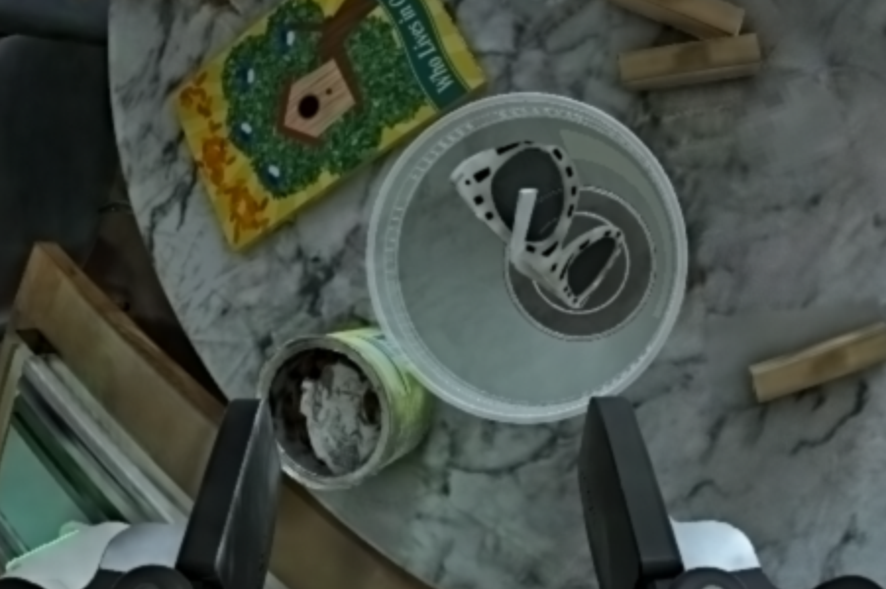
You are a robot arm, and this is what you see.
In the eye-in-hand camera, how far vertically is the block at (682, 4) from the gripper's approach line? up by 4.6 cm
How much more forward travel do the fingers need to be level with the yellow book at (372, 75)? 30.6 cm
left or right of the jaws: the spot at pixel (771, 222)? right
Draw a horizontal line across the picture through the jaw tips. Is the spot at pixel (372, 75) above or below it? above
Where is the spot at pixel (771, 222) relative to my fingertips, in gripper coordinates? right by 17.5 cm; down by 5.4 cm; forward by 19.6 cm
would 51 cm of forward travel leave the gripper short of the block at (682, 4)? no
